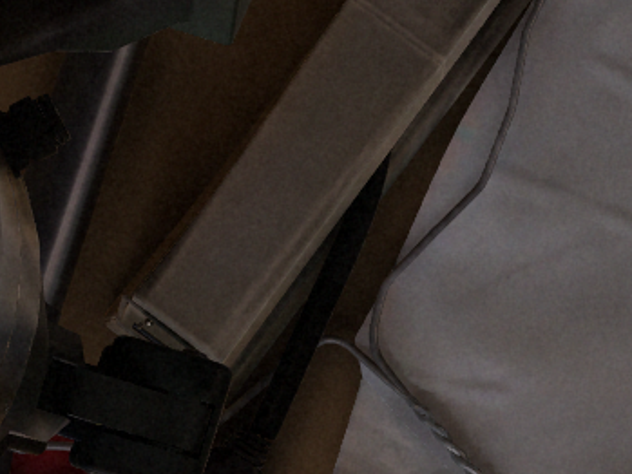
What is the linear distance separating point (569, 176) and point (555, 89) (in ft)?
0.08

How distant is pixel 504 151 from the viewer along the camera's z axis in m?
0.61

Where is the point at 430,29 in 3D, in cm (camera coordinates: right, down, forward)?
(2.8, -5.0, 57.0)

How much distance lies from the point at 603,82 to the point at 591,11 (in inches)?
0.75

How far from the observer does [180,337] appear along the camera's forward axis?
1.897 feet

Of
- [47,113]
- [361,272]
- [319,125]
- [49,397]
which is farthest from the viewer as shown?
[361,272]

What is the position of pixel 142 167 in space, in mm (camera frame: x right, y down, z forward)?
(-45, -18, 617)

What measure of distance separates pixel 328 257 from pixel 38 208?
0.242 ft

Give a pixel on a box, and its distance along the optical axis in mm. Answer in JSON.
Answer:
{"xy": [450, 31], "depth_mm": 569}

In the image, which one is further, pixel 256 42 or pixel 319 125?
pixel 256 42

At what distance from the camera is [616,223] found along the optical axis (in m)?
0.61

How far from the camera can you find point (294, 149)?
57.3 cm

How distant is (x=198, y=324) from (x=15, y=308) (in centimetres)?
23.2

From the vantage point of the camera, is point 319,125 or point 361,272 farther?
point 361,272

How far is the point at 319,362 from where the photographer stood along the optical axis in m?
0.61

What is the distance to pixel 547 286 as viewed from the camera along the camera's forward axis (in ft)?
2.00

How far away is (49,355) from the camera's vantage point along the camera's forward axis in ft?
1.42

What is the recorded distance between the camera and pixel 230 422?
0.61 m
